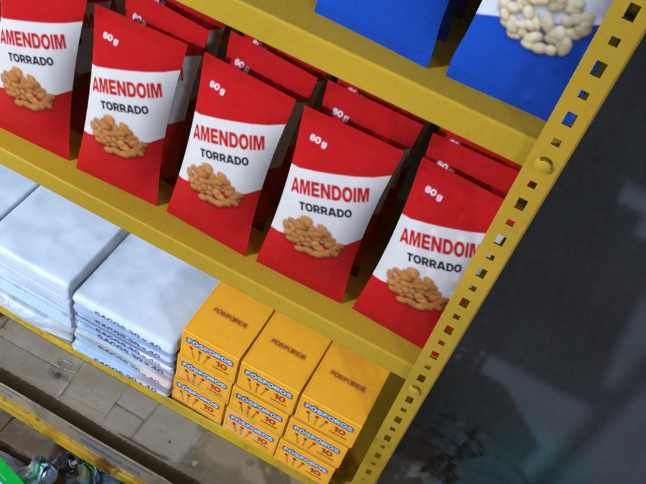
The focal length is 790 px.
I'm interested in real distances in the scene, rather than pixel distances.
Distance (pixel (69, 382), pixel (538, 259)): 98.4 cm
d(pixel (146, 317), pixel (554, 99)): 70.2 cm
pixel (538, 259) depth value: 113.6 cm
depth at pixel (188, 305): 117.8 cm
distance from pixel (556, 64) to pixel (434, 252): 27.3 cm
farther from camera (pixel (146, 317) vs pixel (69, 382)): pixel (69, 382)
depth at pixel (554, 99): 66.7 cm
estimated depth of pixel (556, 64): 64.3 cm
